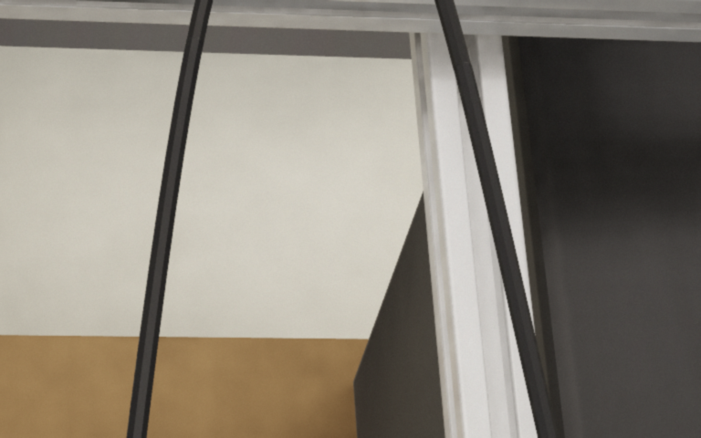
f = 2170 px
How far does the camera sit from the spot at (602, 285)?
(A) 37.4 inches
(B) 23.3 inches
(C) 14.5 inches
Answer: B
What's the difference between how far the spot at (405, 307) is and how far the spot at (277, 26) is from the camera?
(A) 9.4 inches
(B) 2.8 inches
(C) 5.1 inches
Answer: A
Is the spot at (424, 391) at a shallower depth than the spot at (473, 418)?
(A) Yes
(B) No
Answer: B
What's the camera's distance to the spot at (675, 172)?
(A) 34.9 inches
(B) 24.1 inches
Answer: B
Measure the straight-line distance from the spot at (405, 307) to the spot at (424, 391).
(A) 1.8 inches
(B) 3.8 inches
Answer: A
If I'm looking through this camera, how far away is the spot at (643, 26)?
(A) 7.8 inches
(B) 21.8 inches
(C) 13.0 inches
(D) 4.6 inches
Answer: B
